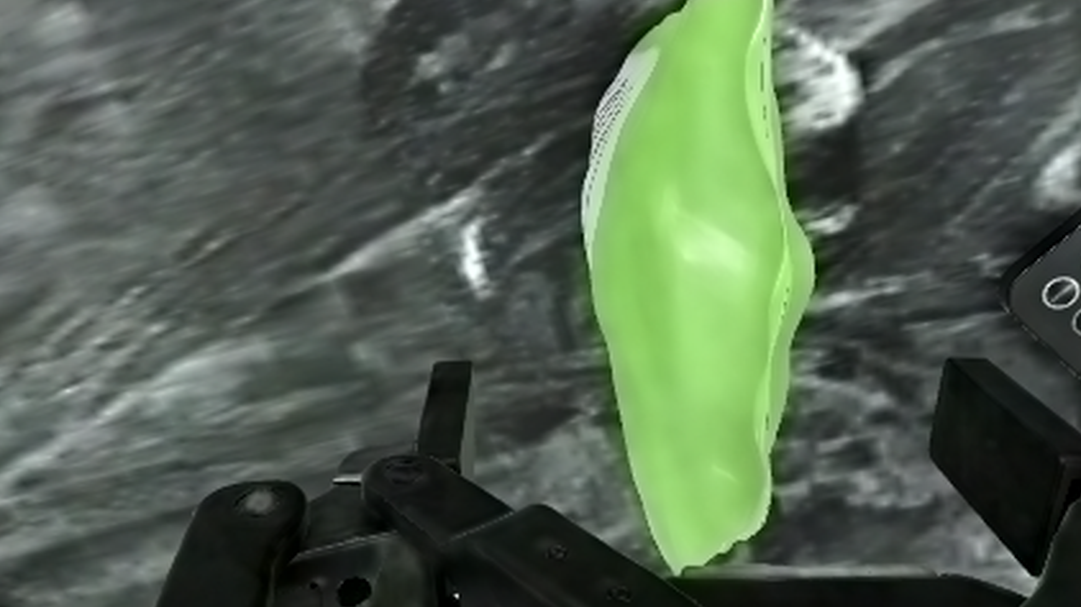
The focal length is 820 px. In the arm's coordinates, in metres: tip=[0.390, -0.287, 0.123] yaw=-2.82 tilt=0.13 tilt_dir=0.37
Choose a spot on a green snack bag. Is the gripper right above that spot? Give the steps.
Green snack bag: at (703, 323)
Going straight down, the gripper lands at: (681, 302)
Error right in the picture ≈ 0.006 m
Error up in the picture ≈ -0.005 m
Picture right, in the arm's axes = (cos(yaw), sin(yaw)) = (cos(-2.82), sin(-2.82)) = (-0.949, -0.316)
Picture up, in the arm's axes = (-sin(yaw), cos(yaw)) = (0.316, -0.949)
Move = error right * picture right + error up * picture up = 0.006 * (-0.949, -0.316) + (-0.005) * (0.316, -0.949) = (-0.007, 0.003) m
Goal = tip + move = (0.390, -0.287) + (-0.007, 0.003) = (0.383, -0.284) m
Length of the move = sqrt((-0.007)^2 + 0.003^2) = 0.008 m
Lined up (within 0.02 m)? 0.008 < 0.02, so yes
